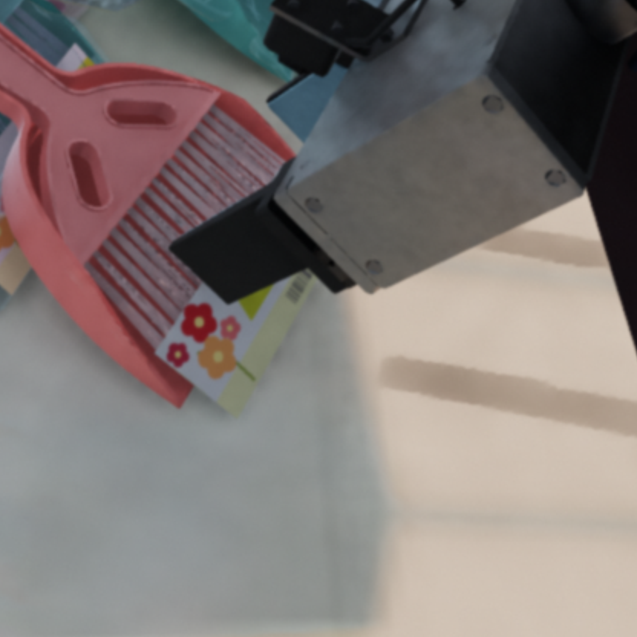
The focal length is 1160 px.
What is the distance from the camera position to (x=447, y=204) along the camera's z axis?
0.316 meters

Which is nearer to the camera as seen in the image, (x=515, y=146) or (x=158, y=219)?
(x=515, y=146)

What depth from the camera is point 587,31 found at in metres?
0.328

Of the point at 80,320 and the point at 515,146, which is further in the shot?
the point at 80,320

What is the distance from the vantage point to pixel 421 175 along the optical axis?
0.312 meters

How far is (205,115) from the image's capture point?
19.48 inches

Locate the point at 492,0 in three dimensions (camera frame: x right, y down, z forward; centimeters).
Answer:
(4.9, -9.0, 32.0)

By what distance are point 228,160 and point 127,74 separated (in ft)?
0.178

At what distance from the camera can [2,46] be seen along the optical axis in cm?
45.8

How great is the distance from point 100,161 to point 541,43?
0.204m

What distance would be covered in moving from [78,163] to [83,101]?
26 millimetres

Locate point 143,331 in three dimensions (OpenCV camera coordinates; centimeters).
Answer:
(-6.5, 0.5, 43.8)

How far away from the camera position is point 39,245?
43.4cm

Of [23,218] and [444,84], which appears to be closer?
[444,84]

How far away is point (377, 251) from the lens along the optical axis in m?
0.338

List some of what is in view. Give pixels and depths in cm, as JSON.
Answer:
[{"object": "coral red brush", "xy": [115, 152], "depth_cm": 45.9}, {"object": "coral red dustpan", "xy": [121, 342], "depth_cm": 43.1}]

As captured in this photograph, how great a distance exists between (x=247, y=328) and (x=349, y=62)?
0.368 ft

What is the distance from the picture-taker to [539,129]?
0.956 ft
